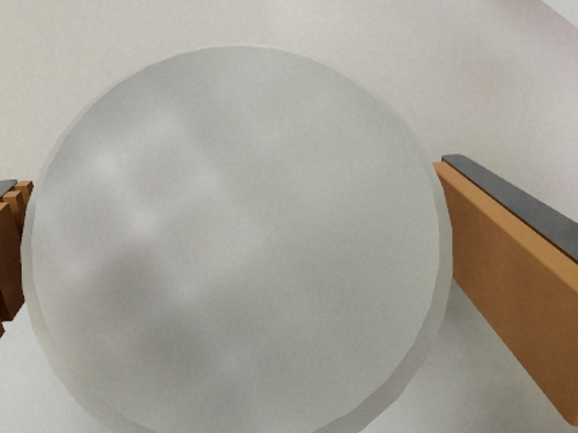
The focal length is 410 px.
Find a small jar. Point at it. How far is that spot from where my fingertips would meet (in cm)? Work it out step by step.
Where the fingertips would meet: at (232, 208), depth ≈ 7.4 cm
Small jar: at (292, 302), depth ≈ 5.0 cm
Forward = object depth − fingertip depth = 5.0 − 7.4 = -2.4 cm
Right of the fingertips ≈ 0.8 cm
Down from the fingertips ≈ 1.0 cm
Total distance = √(forward² + right² + down²) = √((-2.4)² + 0.8² + 1.0²) = 2.7 cm
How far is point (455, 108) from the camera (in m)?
0.105
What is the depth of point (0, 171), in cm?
9.8
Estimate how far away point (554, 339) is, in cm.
4.3
